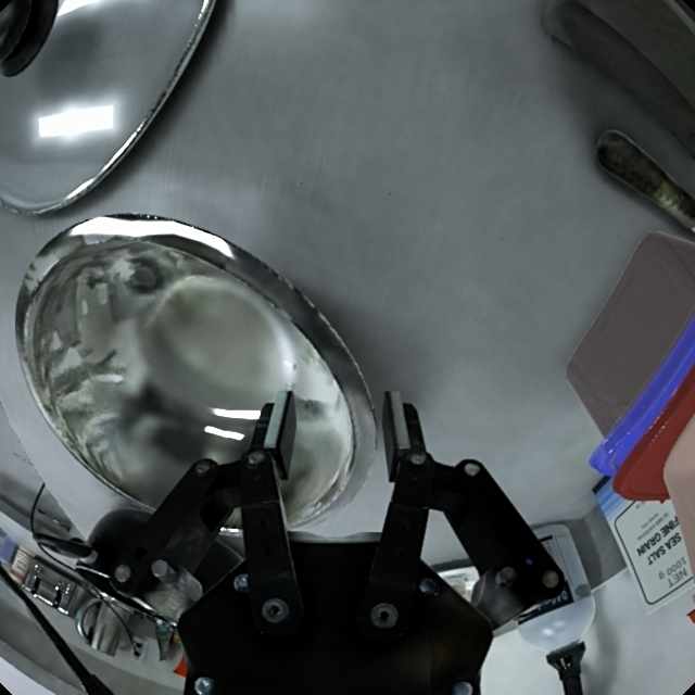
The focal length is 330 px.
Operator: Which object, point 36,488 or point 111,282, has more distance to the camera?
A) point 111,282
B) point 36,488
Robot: B) point 36,488
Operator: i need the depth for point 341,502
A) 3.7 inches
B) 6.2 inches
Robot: B) 6.2 inches
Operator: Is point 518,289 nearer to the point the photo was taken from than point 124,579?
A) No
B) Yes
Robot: A) No
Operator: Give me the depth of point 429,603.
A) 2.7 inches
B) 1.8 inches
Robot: A) 2.7 inches
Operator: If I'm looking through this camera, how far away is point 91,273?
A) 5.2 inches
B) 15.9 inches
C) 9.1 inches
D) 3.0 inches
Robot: A) 5.2 inches
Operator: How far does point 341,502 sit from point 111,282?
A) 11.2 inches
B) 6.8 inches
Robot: B) 6.8 inches
